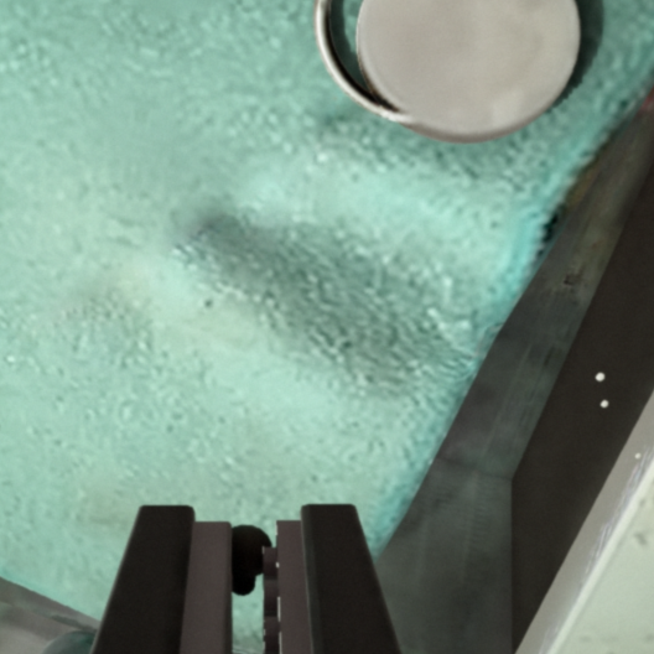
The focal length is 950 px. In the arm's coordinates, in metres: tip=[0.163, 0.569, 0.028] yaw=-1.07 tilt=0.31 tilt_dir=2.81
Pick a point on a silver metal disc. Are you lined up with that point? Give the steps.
Silver metal disc: at (466, 4)
Going straight down, the gripper lands at: (395, 120)
Error right in the image ≈ 0.011 m
Error up in the image ≈ 0.024 m
Image right, in the arm's axes = (cos(yaw), sin(yaw)) = (cos(-1.07), sin(-1.07)) = (0.480, -0.877)
Image up, in the arm's axes = (-sin(yaw), cos(yaw)) = (0.877, 0.480)
Move = error right * image right + error up * image up = 0.011 * (0.480, -0.877) + 0.024 * (0.877, 0.480) = (0.026, 0.002) m
Target = tip + move = (0.163, 0.569) + (0.026, 0.002) = (0.189, 0.571) m
Length of the move = sqrt(0.026^2 + 0.002^2) = 0.026 m
Lined up (within 0.02 m)? 0.026 >= 0.02, so no
